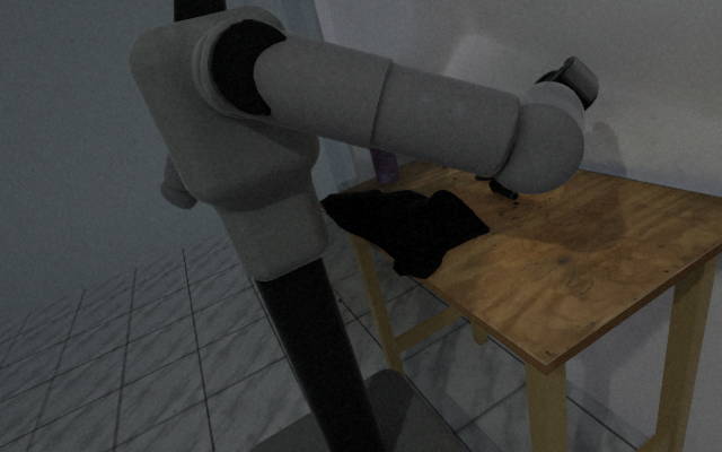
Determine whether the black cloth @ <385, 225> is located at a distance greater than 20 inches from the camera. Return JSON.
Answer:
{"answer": true}
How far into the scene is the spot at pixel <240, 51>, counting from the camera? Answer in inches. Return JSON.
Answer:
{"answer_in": 14}
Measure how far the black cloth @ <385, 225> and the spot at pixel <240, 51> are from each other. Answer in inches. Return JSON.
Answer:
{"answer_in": 23}
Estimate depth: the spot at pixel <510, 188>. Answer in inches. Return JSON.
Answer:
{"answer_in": 15}
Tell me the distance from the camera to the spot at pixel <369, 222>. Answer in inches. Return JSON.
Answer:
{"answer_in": 36}
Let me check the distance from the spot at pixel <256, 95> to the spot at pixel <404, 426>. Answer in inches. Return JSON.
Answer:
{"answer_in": 38}
